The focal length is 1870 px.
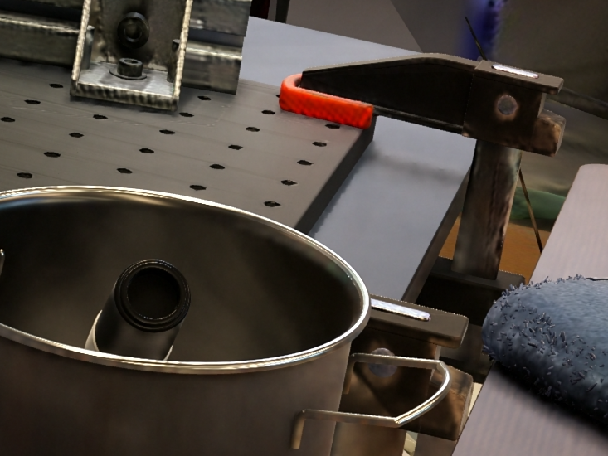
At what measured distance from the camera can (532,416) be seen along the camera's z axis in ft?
1.960

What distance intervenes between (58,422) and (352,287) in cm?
7.8

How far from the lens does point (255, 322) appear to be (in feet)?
1.420

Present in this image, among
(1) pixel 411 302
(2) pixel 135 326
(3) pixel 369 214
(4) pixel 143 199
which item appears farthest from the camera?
(3) pixel 369 214

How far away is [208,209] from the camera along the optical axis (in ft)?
1.415

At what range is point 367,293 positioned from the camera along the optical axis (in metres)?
0.394

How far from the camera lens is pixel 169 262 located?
1.431 ft

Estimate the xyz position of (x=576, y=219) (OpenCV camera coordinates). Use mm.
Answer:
(117, -4, 797)

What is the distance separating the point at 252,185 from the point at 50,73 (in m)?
0.124

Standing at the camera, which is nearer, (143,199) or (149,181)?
(143,199)

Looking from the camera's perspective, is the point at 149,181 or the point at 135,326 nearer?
the point at 135,326

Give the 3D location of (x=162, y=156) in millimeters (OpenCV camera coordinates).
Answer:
(-48, -25, 639)

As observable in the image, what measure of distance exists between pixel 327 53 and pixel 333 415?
1.660 ft

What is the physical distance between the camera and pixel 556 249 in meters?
0.755

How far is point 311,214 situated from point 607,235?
0.667ft

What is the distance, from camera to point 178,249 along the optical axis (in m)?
0.435

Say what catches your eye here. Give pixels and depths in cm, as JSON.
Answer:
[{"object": "blue towel", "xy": [581, 351], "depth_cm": 59.9}]

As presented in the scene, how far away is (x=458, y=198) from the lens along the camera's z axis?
27.53 inches
